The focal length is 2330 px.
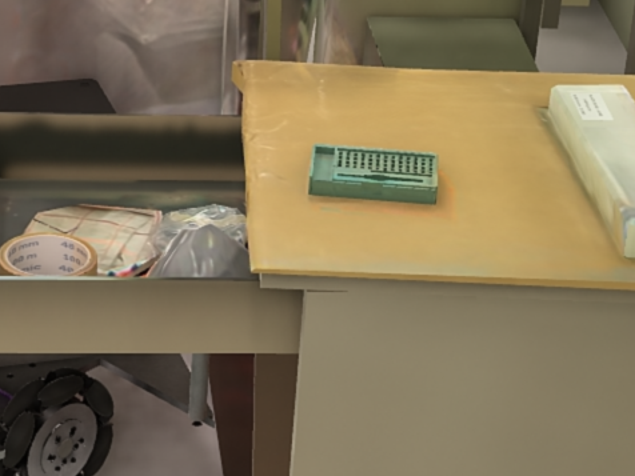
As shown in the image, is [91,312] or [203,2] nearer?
[91,312]

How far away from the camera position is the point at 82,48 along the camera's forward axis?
3.011m

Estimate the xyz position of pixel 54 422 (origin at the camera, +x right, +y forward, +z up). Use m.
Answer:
(-0.297, 2.627, -0.208)

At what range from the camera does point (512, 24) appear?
3045mm

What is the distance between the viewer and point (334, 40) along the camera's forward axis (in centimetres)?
305.3

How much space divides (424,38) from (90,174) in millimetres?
721

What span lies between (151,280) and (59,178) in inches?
13.79

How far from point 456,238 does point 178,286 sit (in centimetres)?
25.5

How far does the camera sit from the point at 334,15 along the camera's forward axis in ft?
9.968

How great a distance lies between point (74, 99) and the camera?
9.663 ft

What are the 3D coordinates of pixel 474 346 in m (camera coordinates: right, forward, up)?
(0.142, 2.118, -0.098)

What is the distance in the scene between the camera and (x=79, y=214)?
2.304 metres

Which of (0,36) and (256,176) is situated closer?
(256,176)

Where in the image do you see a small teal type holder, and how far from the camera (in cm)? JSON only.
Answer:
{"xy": [402, 180], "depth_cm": 216.2}

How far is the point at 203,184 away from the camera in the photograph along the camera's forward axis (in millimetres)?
2410

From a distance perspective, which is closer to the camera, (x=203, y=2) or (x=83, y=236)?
(x=83, y=236)

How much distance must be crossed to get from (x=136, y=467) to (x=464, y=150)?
0.762 metres

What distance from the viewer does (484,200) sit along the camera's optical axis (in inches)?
85.40
